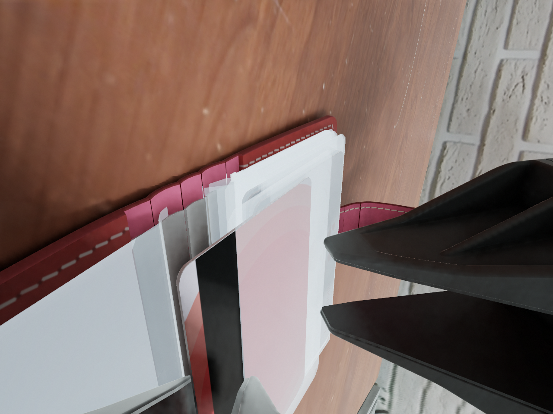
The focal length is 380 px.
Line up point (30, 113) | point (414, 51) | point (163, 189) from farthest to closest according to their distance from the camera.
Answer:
point (414, 51), point (163, 189), point (30, 113)

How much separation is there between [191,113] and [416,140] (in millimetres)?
319

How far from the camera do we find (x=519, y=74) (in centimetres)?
49.6

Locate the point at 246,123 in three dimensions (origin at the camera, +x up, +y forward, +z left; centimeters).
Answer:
(2.2, 9.9, 0.8)

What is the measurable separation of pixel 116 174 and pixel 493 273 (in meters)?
0.092

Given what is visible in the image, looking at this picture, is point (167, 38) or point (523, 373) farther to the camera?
point (523, 373)

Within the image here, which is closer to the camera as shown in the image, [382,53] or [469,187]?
[469,187]

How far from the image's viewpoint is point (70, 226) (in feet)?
0.198

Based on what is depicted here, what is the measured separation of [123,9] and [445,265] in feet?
0.315

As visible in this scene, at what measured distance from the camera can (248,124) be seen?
3.91 inches

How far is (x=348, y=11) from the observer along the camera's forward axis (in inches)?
5.64

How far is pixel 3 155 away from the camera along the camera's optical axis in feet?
0.163

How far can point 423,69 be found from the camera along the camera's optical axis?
1.015 feet

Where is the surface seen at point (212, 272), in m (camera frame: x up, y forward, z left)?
(-0.013, 0.074, 0.013)

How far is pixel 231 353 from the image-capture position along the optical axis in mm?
89

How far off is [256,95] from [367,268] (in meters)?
0.060

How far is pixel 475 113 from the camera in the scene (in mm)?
517

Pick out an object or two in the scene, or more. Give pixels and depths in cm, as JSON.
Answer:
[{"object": "card", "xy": [211, 308], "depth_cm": 7.7}]
